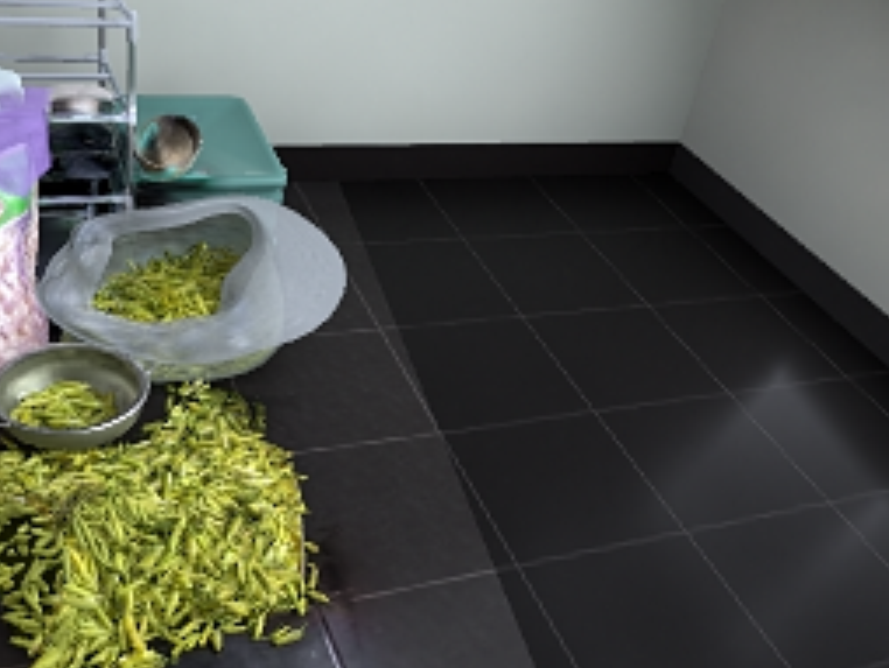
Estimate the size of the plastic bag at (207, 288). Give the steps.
True span ≈ 51.8 cm
Opposite edges: (48, 314), (342, 267)
Span in pixels = √((342 - 48)² + (314 - 267)²) = 298 px
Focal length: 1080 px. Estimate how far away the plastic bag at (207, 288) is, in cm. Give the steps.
Distance from the camera = focal length × true span / span in pixels = 1080 × 51.8 / 298 = 187.7 cm
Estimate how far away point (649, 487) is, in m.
1.958
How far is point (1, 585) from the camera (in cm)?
149.8
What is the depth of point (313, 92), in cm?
256.8
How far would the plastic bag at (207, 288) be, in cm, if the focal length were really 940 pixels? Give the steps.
Distance from the camera = focal length × true span / span in pixels = 940 × 51.8 / 298 = 163.4 cm
